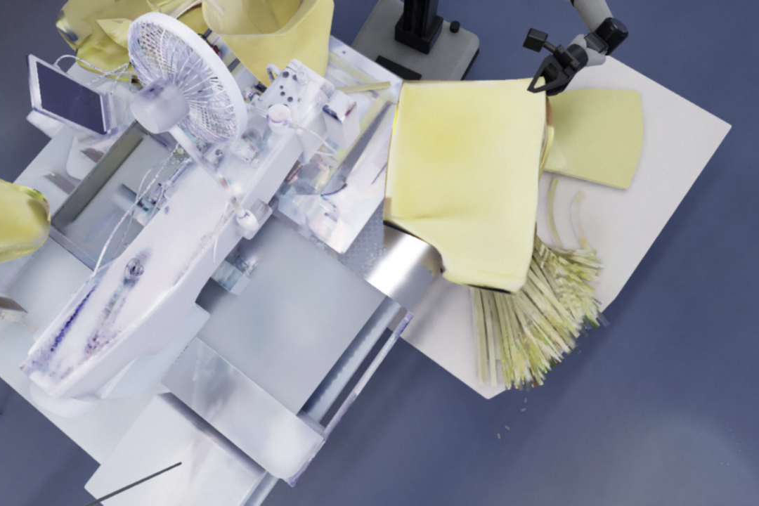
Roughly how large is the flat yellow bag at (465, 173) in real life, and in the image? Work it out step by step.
Physical size ≈ 44.6 cm
Endpoints: (447, 280), (481, 80)
Size in pixels = √((481 - 447)² + (280 - 80)²) = 203 px
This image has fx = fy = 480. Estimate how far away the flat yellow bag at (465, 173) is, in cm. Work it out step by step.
Distance from the camera = focal length × physical size / size in pixels = 480 × 44.6 / 203 = 105.5 cm
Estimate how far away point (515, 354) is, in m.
1.27
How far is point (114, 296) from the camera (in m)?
0.81
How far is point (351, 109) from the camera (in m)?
0.89
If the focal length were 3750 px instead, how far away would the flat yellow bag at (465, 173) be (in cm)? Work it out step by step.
Distance from the camera = focal length × physical size / size in pixels = 3750 × 44.6 / 203 = 823.9 cm
